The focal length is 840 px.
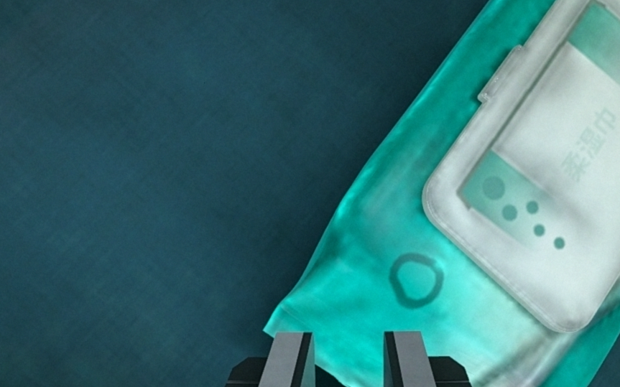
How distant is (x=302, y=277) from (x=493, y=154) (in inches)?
2.69

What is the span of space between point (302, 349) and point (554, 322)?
12.5 centimetres

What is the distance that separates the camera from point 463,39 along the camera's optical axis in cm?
27.3

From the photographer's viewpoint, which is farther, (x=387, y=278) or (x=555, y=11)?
(x=555, y=11)

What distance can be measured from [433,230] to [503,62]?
58 mm

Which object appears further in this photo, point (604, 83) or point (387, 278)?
point (604, 83)

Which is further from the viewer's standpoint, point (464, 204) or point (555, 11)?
point (555, 11)

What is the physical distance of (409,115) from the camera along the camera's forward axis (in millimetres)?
259

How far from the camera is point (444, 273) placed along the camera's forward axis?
0.806 feet

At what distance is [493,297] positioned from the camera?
24.9 cm

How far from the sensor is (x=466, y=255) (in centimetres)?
24.8

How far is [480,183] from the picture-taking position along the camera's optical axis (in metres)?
0.248

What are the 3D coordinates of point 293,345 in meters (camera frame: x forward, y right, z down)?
(0.147, -0.003, 0.027)

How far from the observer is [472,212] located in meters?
0.245

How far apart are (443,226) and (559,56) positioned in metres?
0.069

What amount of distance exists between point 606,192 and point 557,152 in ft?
0.067

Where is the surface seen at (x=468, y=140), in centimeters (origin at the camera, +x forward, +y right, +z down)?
(24.9, 4.7, -1.6)

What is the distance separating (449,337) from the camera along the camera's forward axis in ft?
0.811

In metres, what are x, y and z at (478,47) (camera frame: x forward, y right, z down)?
(0.265, 0.053, -0.046)

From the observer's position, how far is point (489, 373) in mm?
252

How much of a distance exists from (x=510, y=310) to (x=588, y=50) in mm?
87
